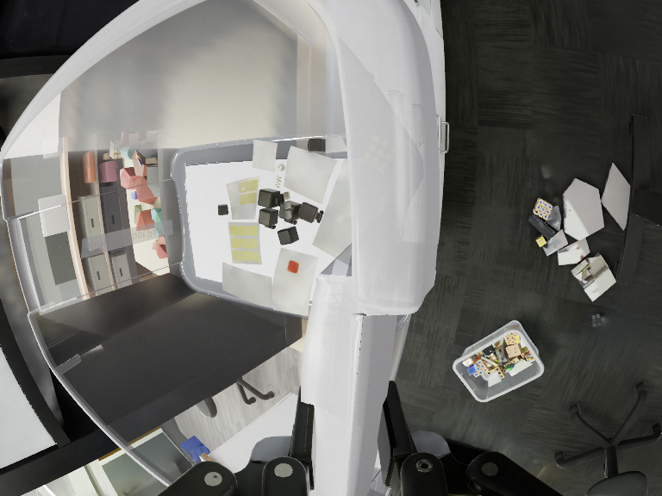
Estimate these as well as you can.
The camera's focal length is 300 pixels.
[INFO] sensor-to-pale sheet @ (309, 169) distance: 13.9 in.
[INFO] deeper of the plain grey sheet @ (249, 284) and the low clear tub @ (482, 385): The low clear tub.
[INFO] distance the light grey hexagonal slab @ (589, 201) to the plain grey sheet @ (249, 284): 43.8 in.
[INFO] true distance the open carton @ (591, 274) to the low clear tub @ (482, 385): 26.6 in.
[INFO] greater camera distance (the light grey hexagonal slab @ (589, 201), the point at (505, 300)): The point at (505, 300).
